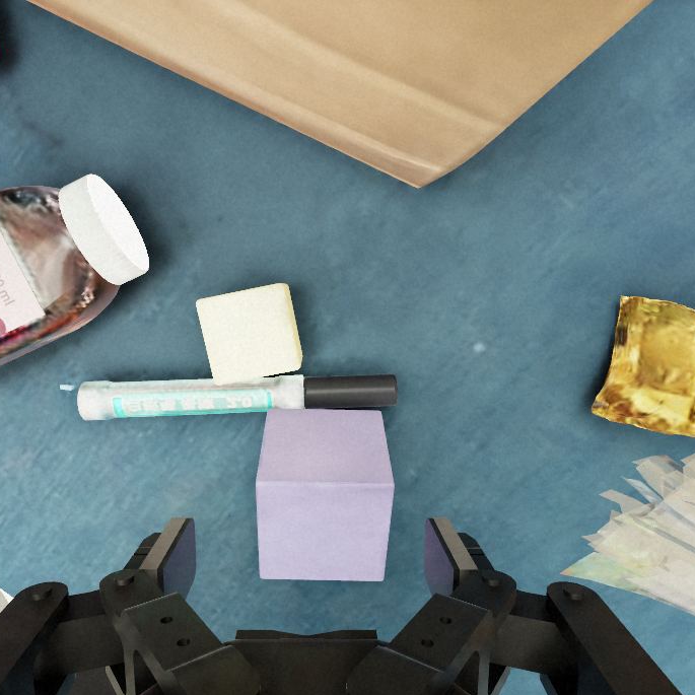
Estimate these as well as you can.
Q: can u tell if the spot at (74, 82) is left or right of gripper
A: left
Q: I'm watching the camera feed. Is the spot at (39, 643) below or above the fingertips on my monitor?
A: below
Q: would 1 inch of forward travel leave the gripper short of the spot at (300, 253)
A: yes
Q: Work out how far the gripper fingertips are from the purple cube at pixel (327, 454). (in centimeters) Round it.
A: 3 centimeters
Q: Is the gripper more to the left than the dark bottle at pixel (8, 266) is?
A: no
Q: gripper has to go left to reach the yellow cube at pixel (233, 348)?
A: yes
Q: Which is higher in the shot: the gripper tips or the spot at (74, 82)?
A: the spot at (74, 82)
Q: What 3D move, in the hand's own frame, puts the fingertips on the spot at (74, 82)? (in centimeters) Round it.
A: 10 centimeters left; 17 centimeters up; 7 centimeters forward
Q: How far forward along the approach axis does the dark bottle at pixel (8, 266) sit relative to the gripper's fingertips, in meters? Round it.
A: 0.03 meters
